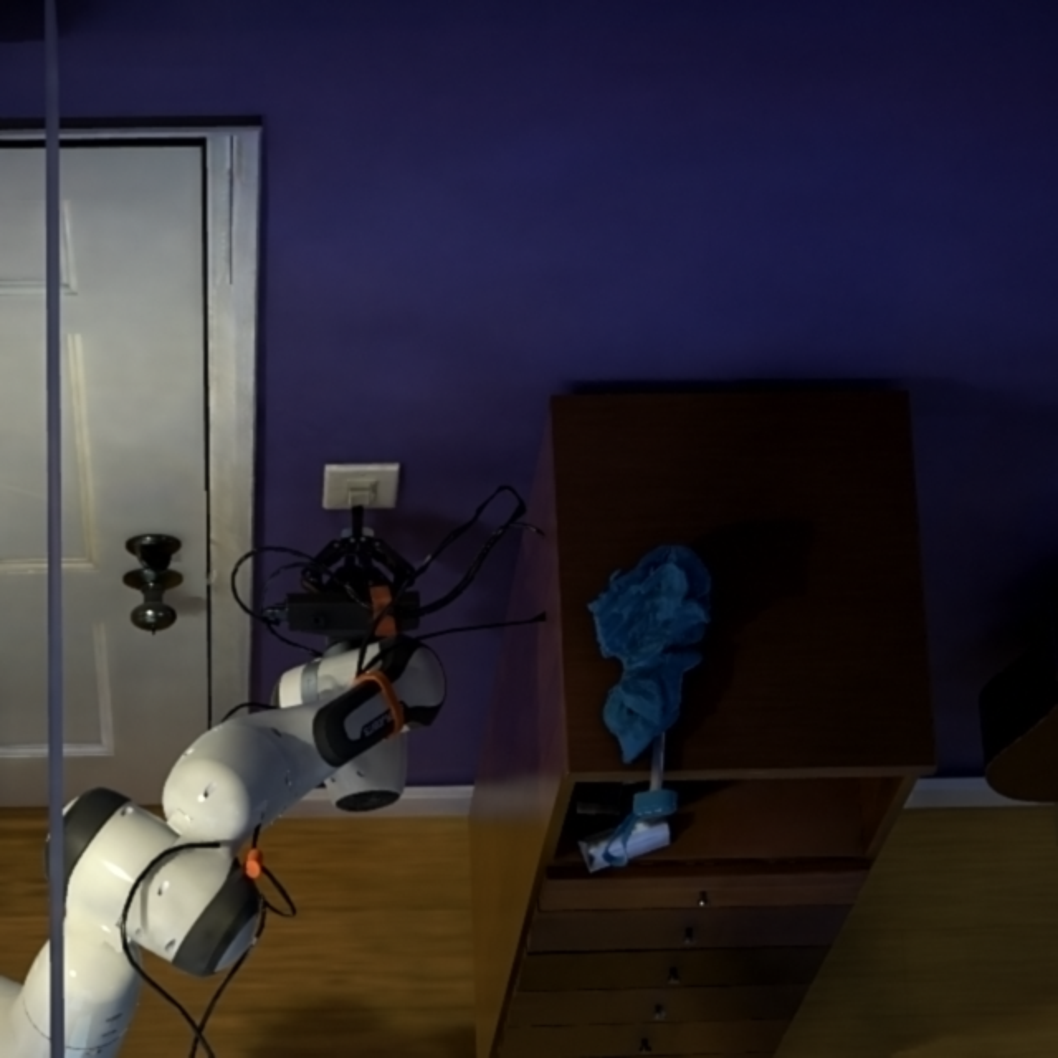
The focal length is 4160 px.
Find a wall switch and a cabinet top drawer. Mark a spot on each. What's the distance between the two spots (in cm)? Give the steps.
Wall switch: at (381, 486), depth ≈ 448.8 cm
Cabinet top drawer: at (817, 875), depth ≈ 448.3 cm
Gap across the image ≈ 63.0 cm
Depth gap = 448.8 - 448.3 = 0.5 cm
Distance = √(gap across the image² + depth gap²) = √(63.0² + 0.5²) = 63.0 cm
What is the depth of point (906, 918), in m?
5.61
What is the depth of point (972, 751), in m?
5.53
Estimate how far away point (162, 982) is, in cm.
550.7
